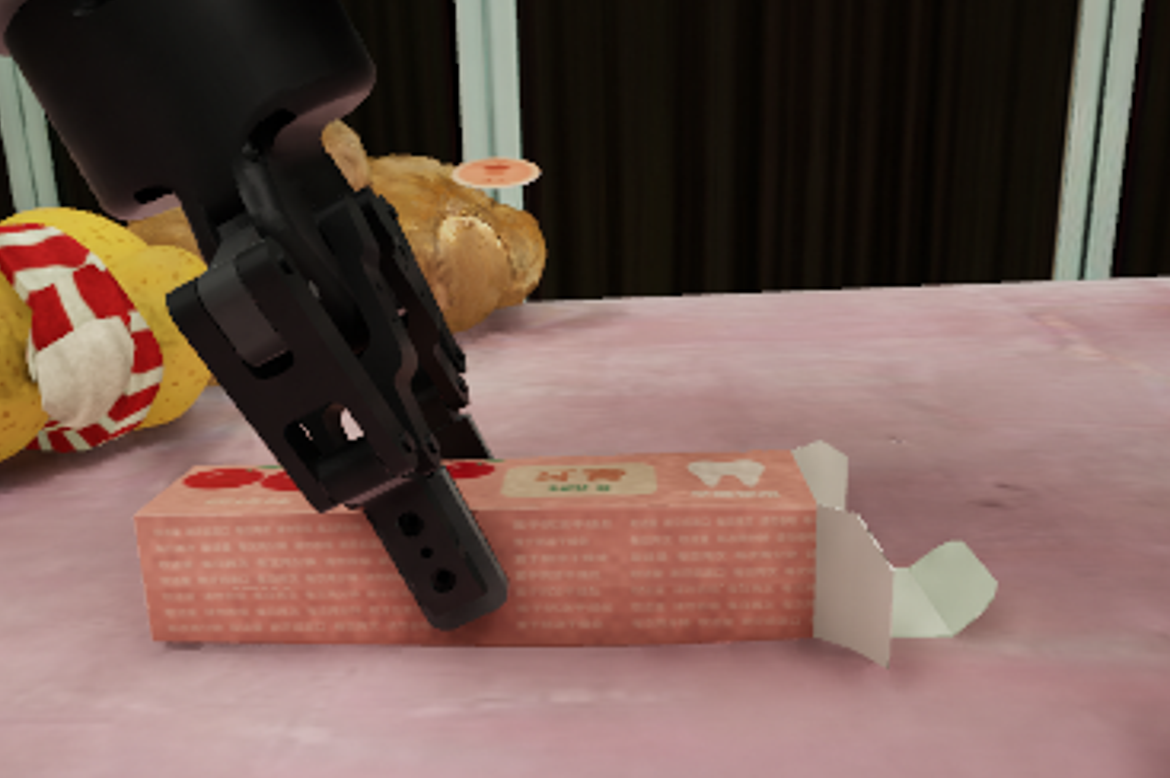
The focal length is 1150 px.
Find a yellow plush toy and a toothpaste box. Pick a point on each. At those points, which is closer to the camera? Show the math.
Yellow plush toy: at (43, 361), depth ≈ 41.0 cm
Toothpaste box: at (575, 530), depth ≈ 28.5 cm
Compare the depths: 28.5 < 41.0
Answer: toothpaste box
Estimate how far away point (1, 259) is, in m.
0.429
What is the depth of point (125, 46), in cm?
24.4
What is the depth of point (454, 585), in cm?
27.9
